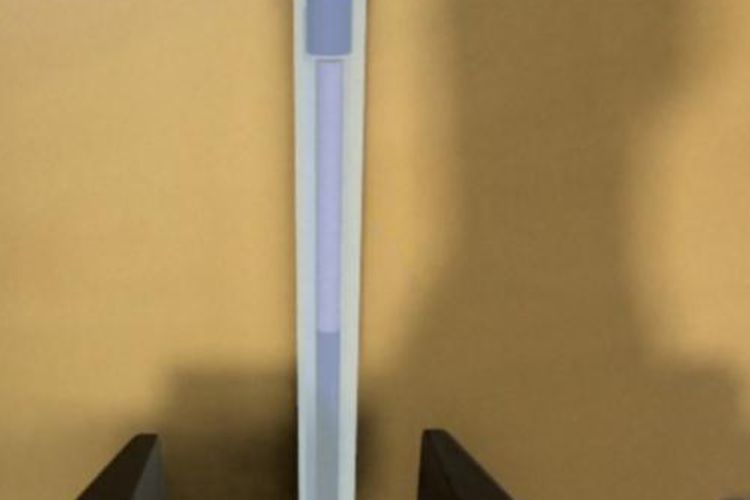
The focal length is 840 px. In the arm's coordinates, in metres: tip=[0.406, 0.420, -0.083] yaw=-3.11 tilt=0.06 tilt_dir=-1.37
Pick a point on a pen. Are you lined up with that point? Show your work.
Pen: pixel (332, 79)
Going straight down, the gripper lands at: (291, 406)
Error right in the image: about 0.005 m
Error up in the image: about 0.050 m
Image right, in the arm's axes = (cos(yaw), sin(yaw)) = (cos(-3.11), sin(-3.11)) = (-1.000, -0.032)
Image up, in the arm's axes = (-sin(yaw), cos(yaw)) = (0.032, -1.000)
Move = error right * image right + error up * image up = 0.005 * (-1.000, -0.032) + 0.050 * (0.032, -1.000) = (-0.003, -0.050) m
New position = tip + move = (0.406, 0.420) + (-0.003, -0.050) = (0.403, 0.370) m
Length of the move = sqrt((-0.003)^2 + (-0.050)^2) = 0.050 m
Lined up (within 0.02 m)? 0.050 >= 0.02, so no
